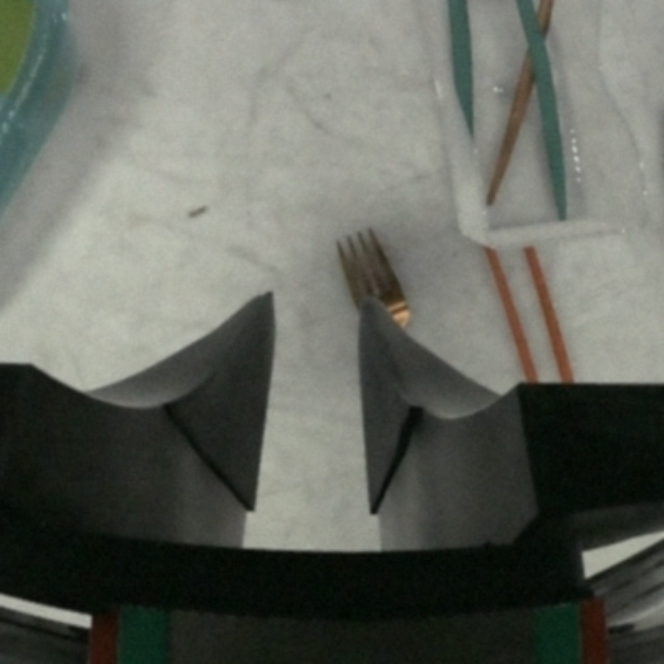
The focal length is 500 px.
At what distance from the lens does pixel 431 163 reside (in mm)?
250

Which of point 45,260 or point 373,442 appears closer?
point 373,442

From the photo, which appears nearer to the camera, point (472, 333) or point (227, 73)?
point (227, 73)

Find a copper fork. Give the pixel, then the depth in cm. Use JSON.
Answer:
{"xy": [398, 310], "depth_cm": 26.7}

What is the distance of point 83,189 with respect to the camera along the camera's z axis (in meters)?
0.26

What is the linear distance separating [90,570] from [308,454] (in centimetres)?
27.5

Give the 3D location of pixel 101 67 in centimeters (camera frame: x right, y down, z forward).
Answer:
(-13.1, -14.8, 23.7)

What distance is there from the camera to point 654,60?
0.747ft

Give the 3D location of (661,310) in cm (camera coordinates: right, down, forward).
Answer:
(20.4, -1.4, 26.7)

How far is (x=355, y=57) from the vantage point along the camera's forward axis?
23.6 cm

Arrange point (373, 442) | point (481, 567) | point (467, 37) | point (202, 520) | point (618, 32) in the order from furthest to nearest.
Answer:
1. point (618, 32)
2. point (467, 37)
3. point (373, 442)
4. point (202, 520)
5. point (481, 567)

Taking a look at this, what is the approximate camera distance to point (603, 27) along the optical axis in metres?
0.23

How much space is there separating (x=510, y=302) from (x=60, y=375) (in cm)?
27.1

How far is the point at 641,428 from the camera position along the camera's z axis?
0.03 metres

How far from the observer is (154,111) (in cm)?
24.4

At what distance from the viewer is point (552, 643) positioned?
0.91 inches

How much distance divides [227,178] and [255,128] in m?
0.03

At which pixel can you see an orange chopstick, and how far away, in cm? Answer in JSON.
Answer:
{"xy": [520, 348], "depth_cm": 26.8}

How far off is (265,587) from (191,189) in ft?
0.85
